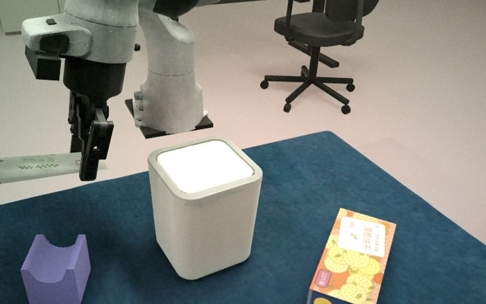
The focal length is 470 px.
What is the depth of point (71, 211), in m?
0.859
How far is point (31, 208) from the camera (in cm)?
85.9
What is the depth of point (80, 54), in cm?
55.3
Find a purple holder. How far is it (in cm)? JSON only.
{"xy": [61, 270], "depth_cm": 67.3}
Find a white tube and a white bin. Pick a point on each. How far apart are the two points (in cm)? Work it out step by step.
White tube: at (69, 165), depth ≈ 63.8 cm
White bin: at (185, 175), depth ≈ 68.2 cm
Gap across the image ≈ 15.2 cm
Depth gap = 68.2 - 63.8 = 4.4 cm
Total distance = √(gap across the image² + depth gap²) = √(15.2² + 4.4²) = 15.8 cm
